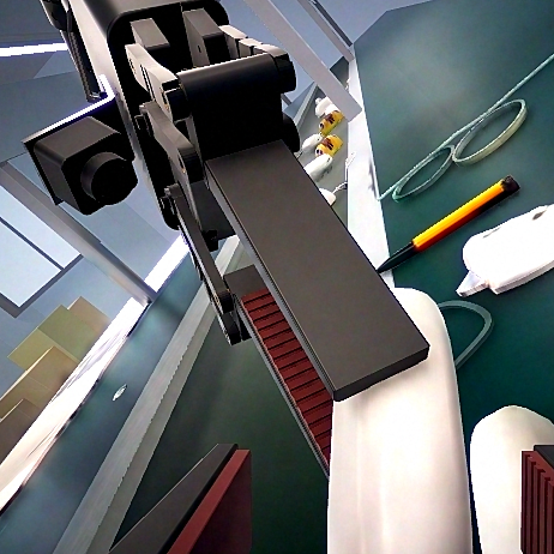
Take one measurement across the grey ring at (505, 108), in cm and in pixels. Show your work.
Physical size ~ 7.9 cm
Opposite edges: (454, 161), (526, 104)
Size in the image = sqrt((526 - 454)**2 + (161 - 104)**2) = 92 px
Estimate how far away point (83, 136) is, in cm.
18.7
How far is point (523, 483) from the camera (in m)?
0.116
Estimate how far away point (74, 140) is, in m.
0.185
